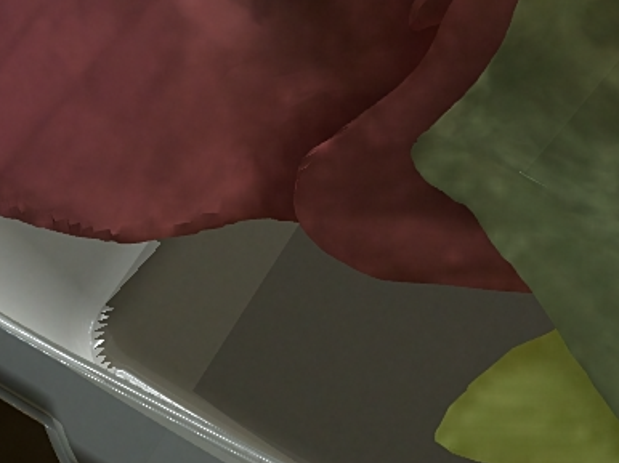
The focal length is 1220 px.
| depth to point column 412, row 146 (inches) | 10.6 |
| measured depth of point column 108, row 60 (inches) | 10.7 |
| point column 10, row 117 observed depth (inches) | 10.4 |
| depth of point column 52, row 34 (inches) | 10.6 |
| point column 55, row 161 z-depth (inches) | 10.5 |
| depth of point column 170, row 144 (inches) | 10.8 |
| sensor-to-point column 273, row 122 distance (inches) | 11.2 |
